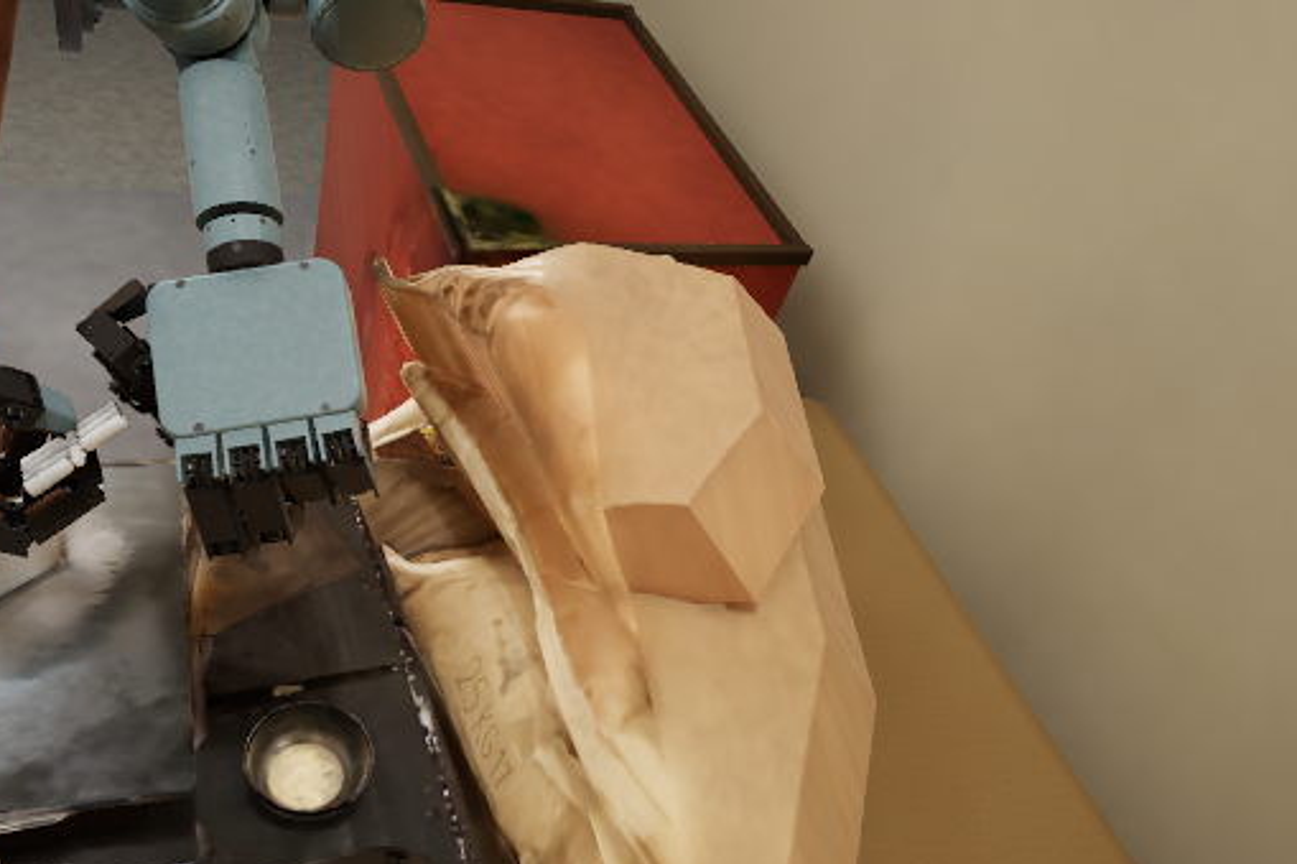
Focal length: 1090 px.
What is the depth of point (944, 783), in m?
1.189
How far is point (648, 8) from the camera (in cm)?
210.7
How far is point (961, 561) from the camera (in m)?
1.483
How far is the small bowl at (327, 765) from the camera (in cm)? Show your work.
Actual size ≈ 10.2 cm
Opposite edges: (262, 805), (351, 716)
Size in pixels = √((351 − 262)² + (805 − 716)²) = 126 px
Distance from the camera = focal length × actual size ÷ size in pixels = 1090 × 10.2 ÷ 126 = 88.2 cm
